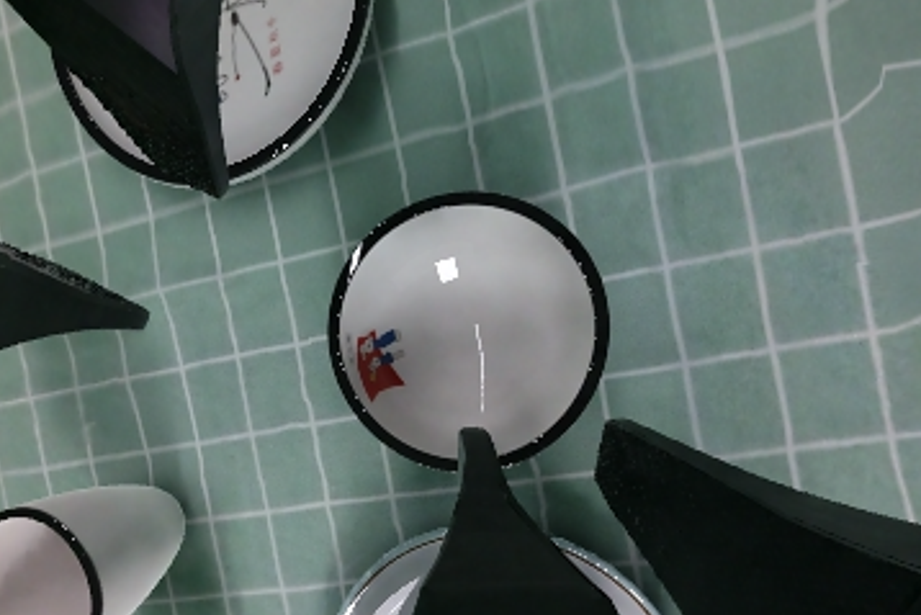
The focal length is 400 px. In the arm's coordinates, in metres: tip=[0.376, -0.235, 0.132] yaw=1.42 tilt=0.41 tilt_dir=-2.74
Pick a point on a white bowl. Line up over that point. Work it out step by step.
White bowl: at (441, 268)
Where the gripper would land: (519, 411)
Offset right in the picture: about -0.035 m
Offset up in the picture: about 0.069 m
Picture right, in the arm's axes = (cos(yaw), sin(yaw)) = (cos(1.42), sin(1.42)) = (0.150, 0.989)
Picture up, in the arm's axes = (-sin(yaw), cos(yaw)) = (-0.989, 0.150)
Move = offset right * picture right + offset up * picture up = -0.035 * (0.150, 0.989) + 0.069 * (-0.989, 0.150) = (-0.073, -0.024) m
Target = tip + move = (0.376, -0.235) + (-0.073, -0.024) = (0.303, -0.259) m
Length of the move = sqrt((-0.073)^2 + (-0.024)^2) = 0.077 m
Lined up already (within 0.02 m)? 0.077 >= 0.02, so no
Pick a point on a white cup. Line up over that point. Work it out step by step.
White cup: at (32, 598)
Where the gripper would land: (519, 411)
Offset right in the picture: about -0.245 m
Offset up in the picture: about -0.092 m
Picture right, in the arm's axes = (cos(yaw), sin(yaw)) = (cos(1.42), sin(1.42)) = (0.150, 0.989)
Picture up, in the arm's axes = (-sin(yaw), cos(yaw)) = (-0.989, 0.150)
Move = offset right * picture right + offset up * picture up = -0.245 * (0.150, 0.989) + (-0.092) * (-0.989, 0.150) = (0.054, -0.256) m
Target = tip + move = (0.376, -0.235) + (0.054, -0.256) = (0.430, -0.491) m
Length of the move = sqrt(0.054^2 + (-0.256)^2) = 0.262 m
Lined up already (within 0.02 m)? 0.262 >= 0.02, so no
